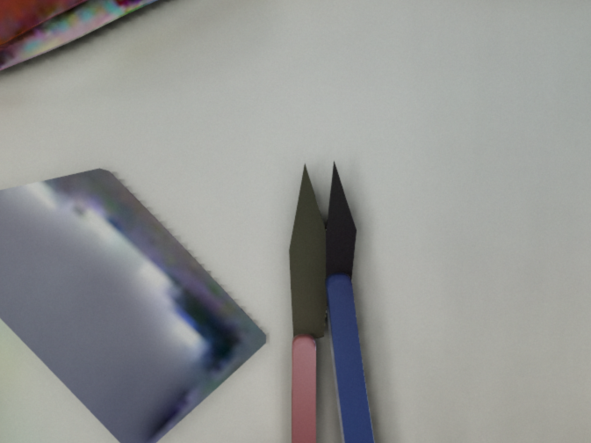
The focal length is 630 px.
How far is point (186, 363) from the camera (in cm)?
18.0
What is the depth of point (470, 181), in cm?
18.2
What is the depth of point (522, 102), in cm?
18.3
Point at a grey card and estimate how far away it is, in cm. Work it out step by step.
Location: (75, 279)
Endpoints: (2, 189), (204, 399)
Span in the image = √((204 - 2)² + (399 - 189)²) = 291 px
Physical span ≈ 8.3 cm
Depth = focal length × physical span / span in the image = 630 × 8.3 / 291 = 18.0 cm
